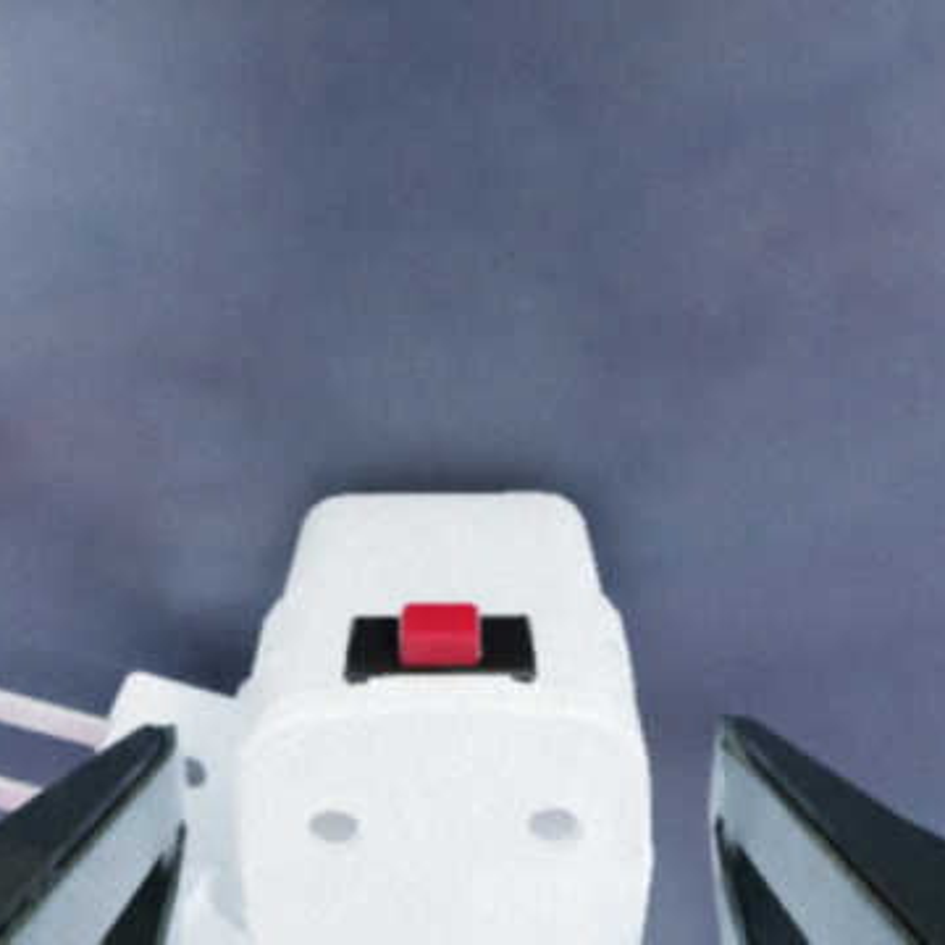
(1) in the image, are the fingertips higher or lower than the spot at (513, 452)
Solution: In the image, the fingertips appear lower than the spot at (513, 452).
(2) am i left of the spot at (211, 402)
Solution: no
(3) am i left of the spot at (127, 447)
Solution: no
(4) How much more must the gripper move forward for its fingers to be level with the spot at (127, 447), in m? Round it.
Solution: 0.03 m or so.
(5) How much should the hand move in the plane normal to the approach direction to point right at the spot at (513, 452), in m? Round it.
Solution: You'd move 0.01 m right and 0.03 m up.
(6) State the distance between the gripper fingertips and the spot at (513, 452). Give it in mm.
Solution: Around 41 mm to the spot at (513, 452).
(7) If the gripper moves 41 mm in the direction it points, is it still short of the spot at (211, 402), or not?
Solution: no
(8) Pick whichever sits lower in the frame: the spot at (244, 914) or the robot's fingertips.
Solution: In the frame, the spot at (244, 914) appears lower than the robot's fingertips.
